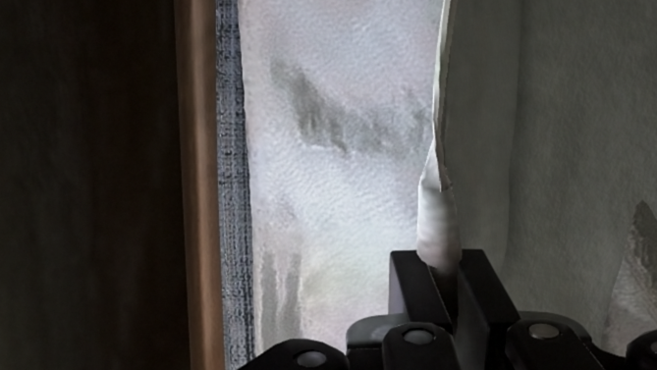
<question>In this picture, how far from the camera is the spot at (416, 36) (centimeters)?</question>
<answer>Roughly 25.4 cm.</answer>
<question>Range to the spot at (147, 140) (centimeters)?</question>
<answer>Roughly 50.3 cm.</answer>
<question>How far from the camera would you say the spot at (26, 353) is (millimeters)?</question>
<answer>Roughly 334 mm.</answer>
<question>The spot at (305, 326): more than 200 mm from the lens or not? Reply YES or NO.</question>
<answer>YES.</answer>
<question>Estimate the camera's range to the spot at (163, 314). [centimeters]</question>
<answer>Roughly 55.9 cm.</answer>
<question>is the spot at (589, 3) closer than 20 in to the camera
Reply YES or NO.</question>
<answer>YES.</answer>
